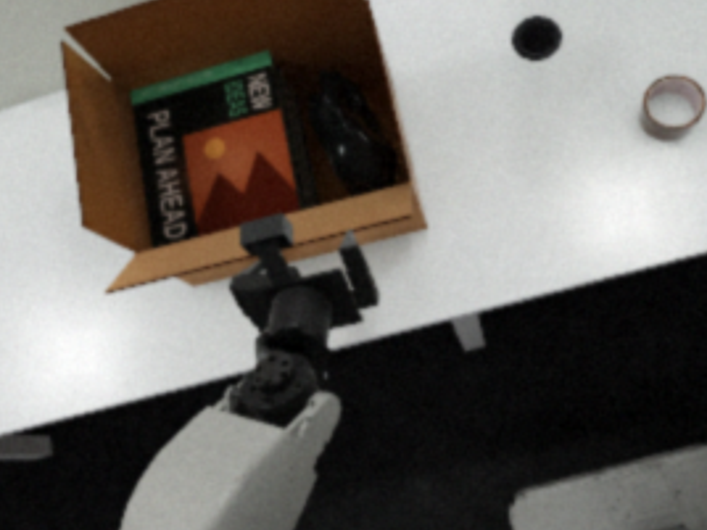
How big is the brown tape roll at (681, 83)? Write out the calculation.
Real size: about 8.6 cm
Edges: (643, 94), (698, 121)
Size in the image = sqrt((698 - 643)^2 + (121 - 94)^2) = 61 px
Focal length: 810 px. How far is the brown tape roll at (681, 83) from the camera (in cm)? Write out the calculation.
Distance from the camera = focal length * real size / size in the image = 810 * 8.6 / 61 = 114.2 cm
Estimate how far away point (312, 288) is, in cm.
76.1
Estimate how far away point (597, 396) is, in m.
1.862
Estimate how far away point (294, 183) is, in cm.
114.8
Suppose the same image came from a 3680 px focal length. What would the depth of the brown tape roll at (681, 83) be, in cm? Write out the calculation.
Distance from the camera = focal length * real size / size in the image = 3680 * 8.6 / 61 = 518.8 cm
